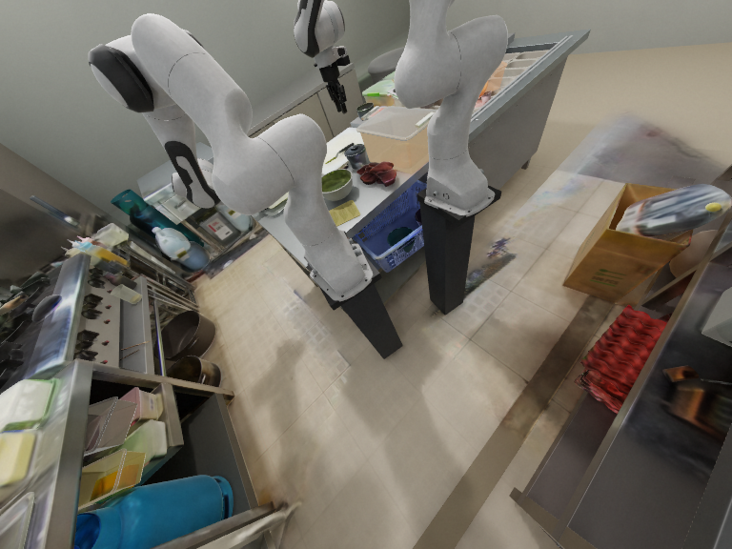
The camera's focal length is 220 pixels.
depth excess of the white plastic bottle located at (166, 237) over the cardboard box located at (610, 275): 39.9 inches
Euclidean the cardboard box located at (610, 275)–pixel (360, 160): 51.5 inches
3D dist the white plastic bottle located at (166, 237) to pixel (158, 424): 71.6 inches
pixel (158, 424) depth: 35.8 inches
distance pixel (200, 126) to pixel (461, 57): 21.3 inches
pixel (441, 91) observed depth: 19.7 inches
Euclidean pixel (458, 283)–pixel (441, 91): 33.9 inches
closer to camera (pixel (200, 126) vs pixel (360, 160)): Pixel (200, 126)
